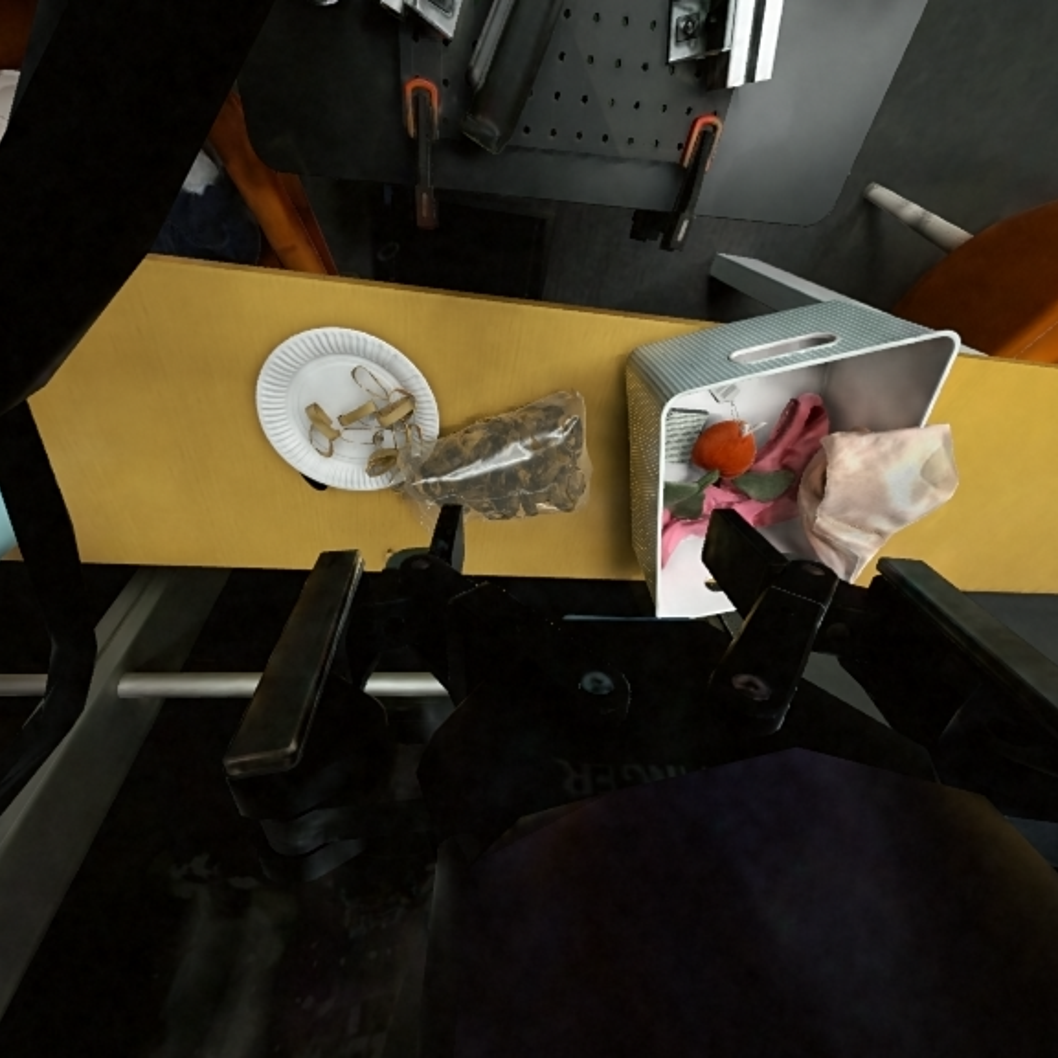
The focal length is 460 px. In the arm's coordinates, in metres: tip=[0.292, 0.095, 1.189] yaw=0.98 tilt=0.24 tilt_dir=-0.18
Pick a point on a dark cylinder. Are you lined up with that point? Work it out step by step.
Dark cylinder: pixel (500, 63)
Where the gripper would land: (473, 202)
Error right in the image ≈ 0.001 m
Error up in the image ≈ 0.157 m
Image right, in the arm's axes = (cos(yaw), sin(yaw)) = (cos(0.98), sin(0.98)) = (0.557, 0.830)
Image up, in the arm's axes = (-sin(yaw), cos(yaw)) = (-0.830, 0.557)
Move = error right × image right + error up × image up = 0.001 × (0.557, 0.830) + 0.157 × (-0.830, 0.557) = (-0.130, 0.088) m
New position = tip + move = (0.292, 0.095) + (-0.130, 0.088) = (0.162, 0.183) m
Distance to move = √((-0.130)² + 0.088²) = 0.157 m
Lined up (within 0.02 m)? 0.157 ≥ 0.02, so no
